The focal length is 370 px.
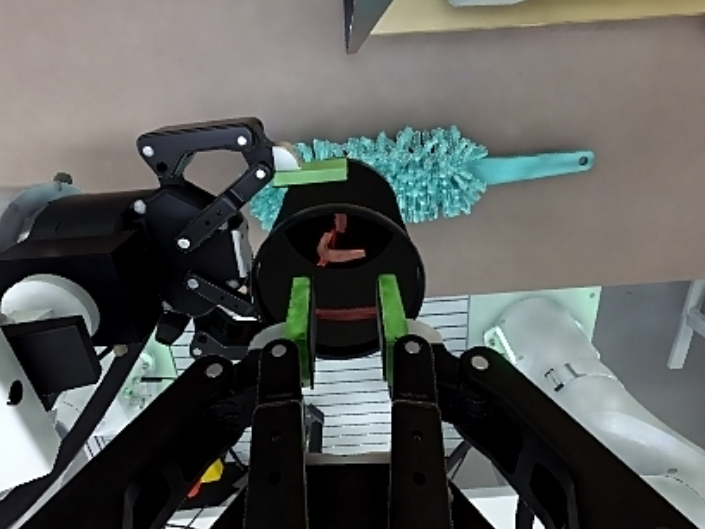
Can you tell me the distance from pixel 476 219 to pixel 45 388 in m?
0.451

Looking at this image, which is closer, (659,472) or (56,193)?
(56,193)

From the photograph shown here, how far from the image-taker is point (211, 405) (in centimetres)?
10.8

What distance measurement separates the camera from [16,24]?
1.150 ft

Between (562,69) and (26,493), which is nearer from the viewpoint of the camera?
(26,493)

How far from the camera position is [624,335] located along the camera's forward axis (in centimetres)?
170.9

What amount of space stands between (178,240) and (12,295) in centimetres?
7.0

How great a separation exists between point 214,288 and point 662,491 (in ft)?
1.630

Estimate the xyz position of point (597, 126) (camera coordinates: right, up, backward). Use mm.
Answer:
(295, 171, -426)

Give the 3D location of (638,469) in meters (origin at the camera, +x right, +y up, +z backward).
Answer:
(0.349, -0.240, -0.505)

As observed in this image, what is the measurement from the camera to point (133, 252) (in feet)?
0.584

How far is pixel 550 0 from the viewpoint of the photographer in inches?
8.89

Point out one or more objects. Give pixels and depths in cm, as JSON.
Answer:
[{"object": "teal duster", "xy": [442, 173], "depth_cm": 37.8}]

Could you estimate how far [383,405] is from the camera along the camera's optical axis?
0.837 m

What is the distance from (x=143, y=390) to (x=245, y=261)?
0.690 m

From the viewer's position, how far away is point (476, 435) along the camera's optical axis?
0.120 meters

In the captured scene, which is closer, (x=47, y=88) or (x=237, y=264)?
(x=237, y=264)

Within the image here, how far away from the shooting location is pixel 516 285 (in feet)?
1.753
